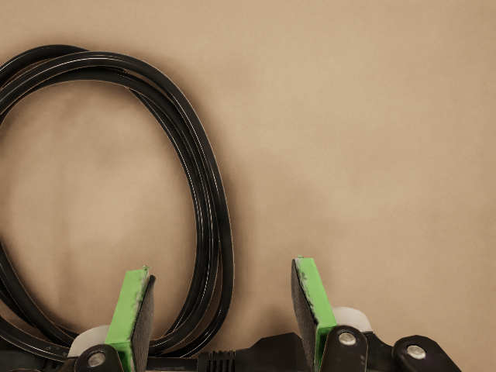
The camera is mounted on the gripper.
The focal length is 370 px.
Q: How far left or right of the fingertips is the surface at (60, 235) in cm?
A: 8.4 left
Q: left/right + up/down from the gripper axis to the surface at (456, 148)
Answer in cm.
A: 13.1 right, then 3.2 up
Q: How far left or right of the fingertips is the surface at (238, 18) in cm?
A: 1.2 right
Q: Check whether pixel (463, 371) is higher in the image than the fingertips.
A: no
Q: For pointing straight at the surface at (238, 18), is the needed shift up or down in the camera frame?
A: up
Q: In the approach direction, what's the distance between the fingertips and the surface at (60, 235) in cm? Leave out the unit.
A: 4.7
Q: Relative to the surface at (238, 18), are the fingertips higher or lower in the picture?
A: lower
